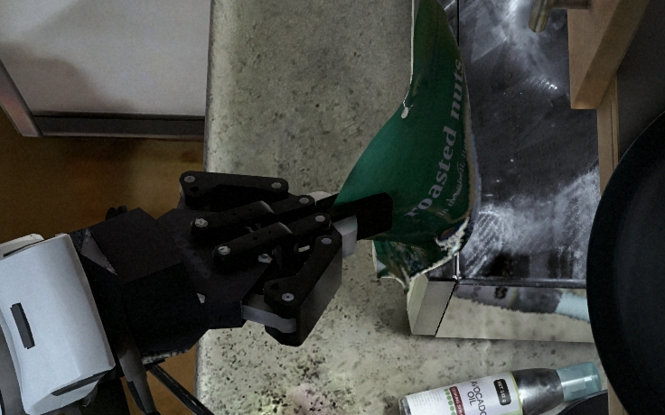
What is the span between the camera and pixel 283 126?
5.384 feet

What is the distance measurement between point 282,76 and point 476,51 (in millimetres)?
350

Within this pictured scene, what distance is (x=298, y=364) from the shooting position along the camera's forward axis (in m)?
1.57

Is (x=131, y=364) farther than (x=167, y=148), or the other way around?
(x=167, y=148)

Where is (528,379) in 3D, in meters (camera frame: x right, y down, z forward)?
(0.203, 0.178, 1.514)

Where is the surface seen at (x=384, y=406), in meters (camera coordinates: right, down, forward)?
(0.055, 0.212, 1.554)

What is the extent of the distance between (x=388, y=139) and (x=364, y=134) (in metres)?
0.87

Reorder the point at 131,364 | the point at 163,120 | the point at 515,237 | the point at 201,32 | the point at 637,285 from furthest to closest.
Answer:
the point at 163,120
the point at 201,32
the point at 515,237
the point at 637,285
the point at 131,364

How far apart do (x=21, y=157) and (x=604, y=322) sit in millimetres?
1793

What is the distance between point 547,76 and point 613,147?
0.40m

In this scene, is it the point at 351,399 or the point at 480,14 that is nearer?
the point at 480,14

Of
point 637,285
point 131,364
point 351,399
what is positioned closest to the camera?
point 131,364

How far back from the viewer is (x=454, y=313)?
4.696ft

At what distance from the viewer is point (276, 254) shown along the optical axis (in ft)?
2.44

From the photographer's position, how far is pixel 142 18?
204.7 centimetres

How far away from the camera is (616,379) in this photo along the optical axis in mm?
892

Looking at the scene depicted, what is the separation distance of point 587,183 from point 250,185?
0.61m

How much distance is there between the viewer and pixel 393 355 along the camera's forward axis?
1570 millimetres

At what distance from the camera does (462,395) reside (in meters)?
1.51

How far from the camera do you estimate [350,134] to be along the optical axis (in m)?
1.64

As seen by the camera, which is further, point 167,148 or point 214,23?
point 167,148

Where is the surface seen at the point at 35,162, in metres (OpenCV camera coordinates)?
(-0.515, -0.078, 2.538)

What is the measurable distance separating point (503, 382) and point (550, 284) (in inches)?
9.28
